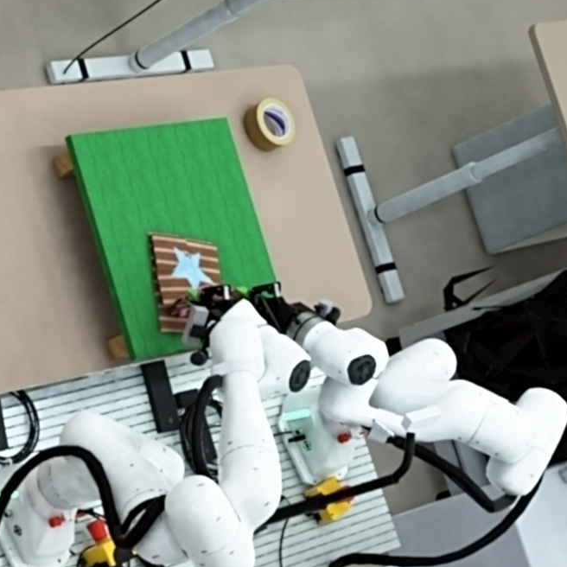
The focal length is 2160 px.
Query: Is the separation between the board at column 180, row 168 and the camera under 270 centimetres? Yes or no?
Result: no
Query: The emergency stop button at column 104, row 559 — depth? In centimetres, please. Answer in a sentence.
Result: Seen from the camera, the emergency stop button at column 104, row 559 lies at a depth of 428 centimetres.
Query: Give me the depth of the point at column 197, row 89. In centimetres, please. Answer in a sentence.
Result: The estimated depth of the point at column 197, row 89 from the camera is 474 centimetres.
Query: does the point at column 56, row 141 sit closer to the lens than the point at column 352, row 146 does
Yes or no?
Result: yes
